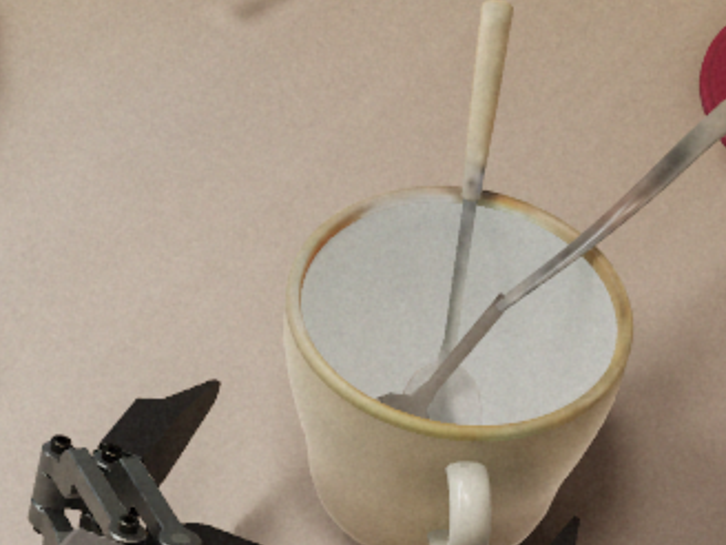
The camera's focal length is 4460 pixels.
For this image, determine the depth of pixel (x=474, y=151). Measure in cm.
120 cm

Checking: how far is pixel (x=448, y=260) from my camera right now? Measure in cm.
123 cm

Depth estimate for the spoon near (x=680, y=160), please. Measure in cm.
121 cm

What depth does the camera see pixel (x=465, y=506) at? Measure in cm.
115 cm

